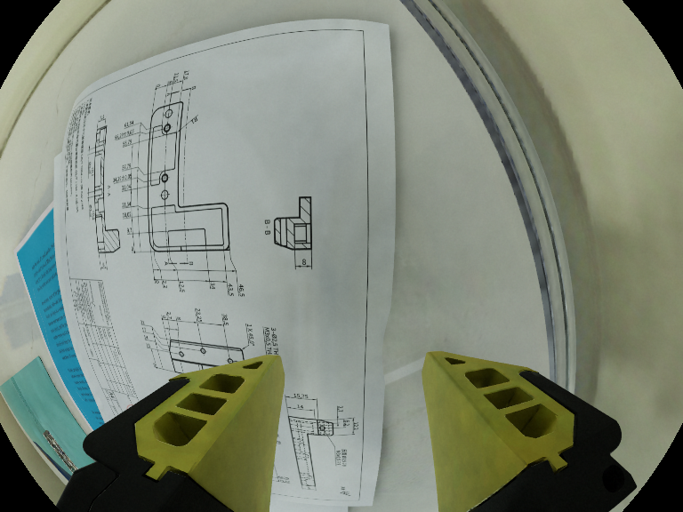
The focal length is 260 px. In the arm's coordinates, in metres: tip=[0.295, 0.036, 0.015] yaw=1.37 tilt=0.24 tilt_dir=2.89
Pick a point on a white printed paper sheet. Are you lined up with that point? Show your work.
White printed paper sheet: at (182, 227)
Spot straight below the gripper: (351, 340)
Error right in the image ≈ -0.076 m
Error up in the image ≈ 0.052 m
Image right, in the arm's axes = (cos(yaw), sin(yaw)) = (cos(1.37), sin(1.37)) = (0.199, 0.980)
Image up, in the arm's axes = (-sin(yaw), cos(yaw)) = (-0.980, 0.199)
Move = error right × image right + error up × image up = -0.076 × (0.199, 0.980) + 0.052 × (-0.980, 0.199) = (-0.066, -0.064) m
Target = tip + move = (0.295, 0.036) + (-0.066, -0.064) = (0.229, -0.028) m
Length of the move = √((-0.066)² + (-0.064)²) = 0.092 m
Lined up (within 0.02 m)? 0.092 ≥ 0.02, so no
